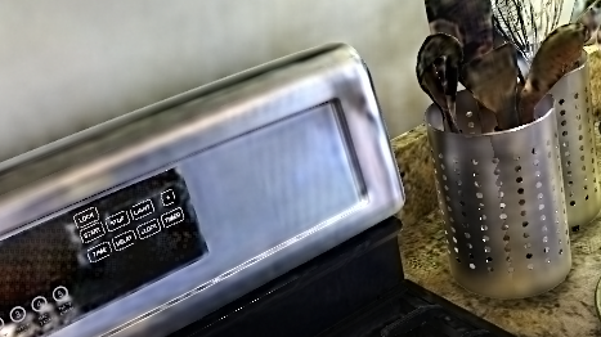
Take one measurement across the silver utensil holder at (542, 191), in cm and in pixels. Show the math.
True size ≈ 11.6 cm
Edge pixels: (438, 199), (563, 186)
Apparent size = √((563 - 438)² + (199 - 186)²) = 126 px
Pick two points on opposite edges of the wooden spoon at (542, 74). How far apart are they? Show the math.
True size ≈ 10.1 cm
Edge pixels: (517, 109), (580, 23)
Apparent size = √((580 - 517)² + (109 - 23)²) = 107 px
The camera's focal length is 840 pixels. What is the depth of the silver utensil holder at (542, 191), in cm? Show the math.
Distance from the camera = focal length × true size / apparent size = 840 × 11.6 / 126 = 77.3 cm
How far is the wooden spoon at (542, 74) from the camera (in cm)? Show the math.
Distance from the camera = focal length × true size / apparent size = 840 × 10.1 / 107 = 79.3 cm
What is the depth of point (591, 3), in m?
0.89
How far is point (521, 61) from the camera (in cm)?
90.8
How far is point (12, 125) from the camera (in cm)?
77.2
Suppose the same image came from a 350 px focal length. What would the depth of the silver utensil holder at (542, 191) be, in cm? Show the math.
Distance from the camera = focal length × true size / apparent size = 350 × 11.6 / 126 = 32.2 cm
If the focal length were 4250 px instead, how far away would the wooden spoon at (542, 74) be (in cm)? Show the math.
Distance from the camera = focal length × true size / apparent size = 4250 × 10.1 / 107 = 401.2 cm
